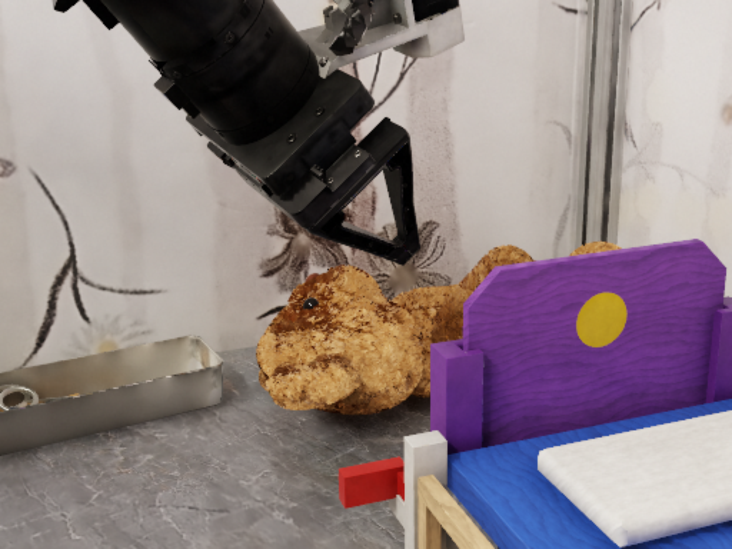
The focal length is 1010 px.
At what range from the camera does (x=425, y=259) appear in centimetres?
98.7

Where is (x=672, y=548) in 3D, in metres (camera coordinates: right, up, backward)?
(0.128, -0.114, -0.421)

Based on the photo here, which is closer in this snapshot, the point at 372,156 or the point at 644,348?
the point at 372,156

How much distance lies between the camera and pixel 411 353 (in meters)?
0.723

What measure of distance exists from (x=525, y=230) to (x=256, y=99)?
0.592 metres

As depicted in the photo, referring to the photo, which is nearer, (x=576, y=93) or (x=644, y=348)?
(x=644, y=348)

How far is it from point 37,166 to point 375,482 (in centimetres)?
46.7

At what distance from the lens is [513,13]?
0.943 meters

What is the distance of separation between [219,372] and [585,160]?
0.441 metres

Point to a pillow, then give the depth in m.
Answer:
(665, 462), 0.460 m

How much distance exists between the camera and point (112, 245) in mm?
876

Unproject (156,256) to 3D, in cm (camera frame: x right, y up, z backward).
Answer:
(-18.5, 1.6, -89.2)

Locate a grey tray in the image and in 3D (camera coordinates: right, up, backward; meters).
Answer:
(190, 385), at (-0.132, -0.084, -0.763)

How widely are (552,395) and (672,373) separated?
0.242 feet

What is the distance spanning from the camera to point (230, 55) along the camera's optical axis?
0.447m

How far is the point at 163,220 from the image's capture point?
2.907ft

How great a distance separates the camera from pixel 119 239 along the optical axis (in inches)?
34.51

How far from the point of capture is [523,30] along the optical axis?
0.952 meters

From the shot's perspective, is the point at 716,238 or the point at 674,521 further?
the point at 716,238
